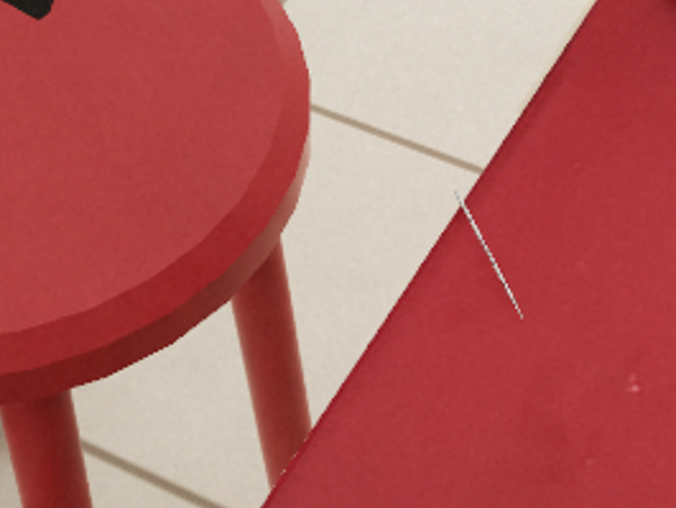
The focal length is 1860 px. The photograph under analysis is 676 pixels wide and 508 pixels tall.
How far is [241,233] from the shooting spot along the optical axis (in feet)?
2.48

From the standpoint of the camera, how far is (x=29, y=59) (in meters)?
0.82

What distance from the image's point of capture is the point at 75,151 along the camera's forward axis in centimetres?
78.5

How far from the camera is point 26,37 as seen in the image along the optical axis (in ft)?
2.73

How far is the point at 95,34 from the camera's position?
2.726 feet

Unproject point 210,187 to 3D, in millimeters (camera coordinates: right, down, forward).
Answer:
(-53, -27, 765)

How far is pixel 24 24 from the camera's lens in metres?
0.84

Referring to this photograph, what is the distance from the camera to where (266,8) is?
2.739 feet

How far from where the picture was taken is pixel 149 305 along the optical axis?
73.1 cm

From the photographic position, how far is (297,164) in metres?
0.79
